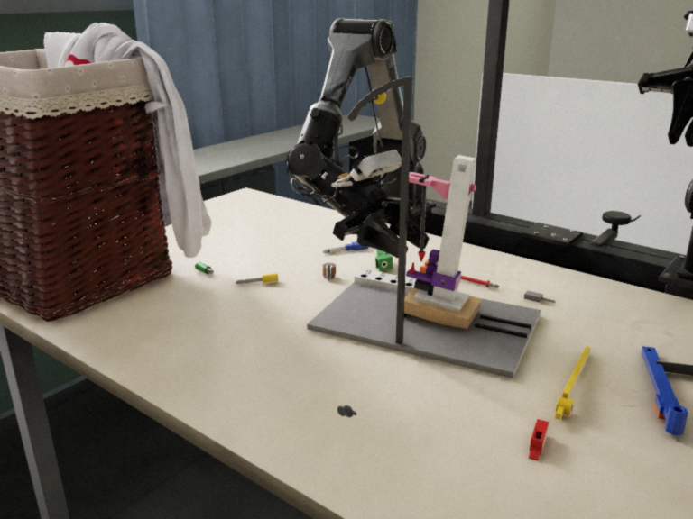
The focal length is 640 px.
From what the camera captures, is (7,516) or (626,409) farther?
(7,516)

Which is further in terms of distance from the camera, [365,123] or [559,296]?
[365,123]

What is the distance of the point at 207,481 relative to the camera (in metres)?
1.709

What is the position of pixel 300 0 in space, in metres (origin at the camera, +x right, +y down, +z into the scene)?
(-0.168, -0.938, 2.326)

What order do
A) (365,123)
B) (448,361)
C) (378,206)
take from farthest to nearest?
1. (365,123)
2. (378,206)
3. (448,361)

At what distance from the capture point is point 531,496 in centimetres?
62.7

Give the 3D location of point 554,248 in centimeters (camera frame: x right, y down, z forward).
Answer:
(40.6, -2.2, 125.5)

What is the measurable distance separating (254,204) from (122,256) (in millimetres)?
505

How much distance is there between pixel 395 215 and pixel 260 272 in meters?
0.285

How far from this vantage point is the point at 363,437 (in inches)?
27.99

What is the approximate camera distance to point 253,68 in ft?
7.289

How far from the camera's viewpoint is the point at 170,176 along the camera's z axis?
1011 millimetres

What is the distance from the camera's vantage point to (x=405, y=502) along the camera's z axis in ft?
2.037

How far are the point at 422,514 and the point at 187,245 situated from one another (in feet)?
1.903

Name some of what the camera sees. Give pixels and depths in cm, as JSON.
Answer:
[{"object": "collar", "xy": [436, 282], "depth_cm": 92.5}, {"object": "blue bar", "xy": [676, 421], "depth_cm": 69.9}, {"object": "grey board", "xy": [384, 297], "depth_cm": 100.9}]

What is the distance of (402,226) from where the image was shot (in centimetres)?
81.1

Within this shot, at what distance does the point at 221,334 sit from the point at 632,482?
55.5cm

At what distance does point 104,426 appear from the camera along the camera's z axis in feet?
6.316
